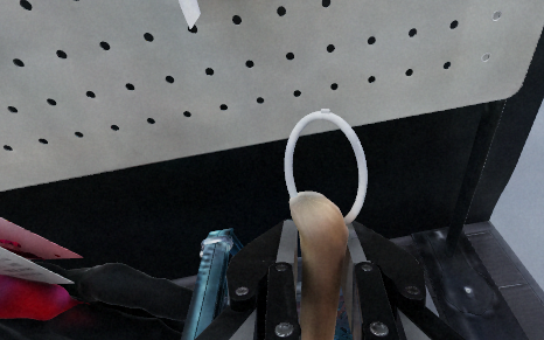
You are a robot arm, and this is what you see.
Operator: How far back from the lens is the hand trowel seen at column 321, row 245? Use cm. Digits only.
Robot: 9.4
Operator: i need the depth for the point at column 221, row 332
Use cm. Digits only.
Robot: 7.3
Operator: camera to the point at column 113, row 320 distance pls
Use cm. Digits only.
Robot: 20.0
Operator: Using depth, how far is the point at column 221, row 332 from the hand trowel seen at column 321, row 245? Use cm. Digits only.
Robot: 3.9
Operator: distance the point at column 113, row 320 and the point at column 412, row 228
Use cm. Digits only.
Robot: 38.5
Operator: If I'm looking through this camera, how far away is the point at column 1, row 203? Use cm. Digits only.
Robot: 35.7
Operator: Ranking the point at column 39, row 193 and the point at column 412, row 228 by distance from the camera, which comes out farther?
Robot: point at column 412, row 228
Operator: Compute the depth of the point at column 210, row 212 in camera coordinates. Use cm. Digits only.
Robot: 38.0
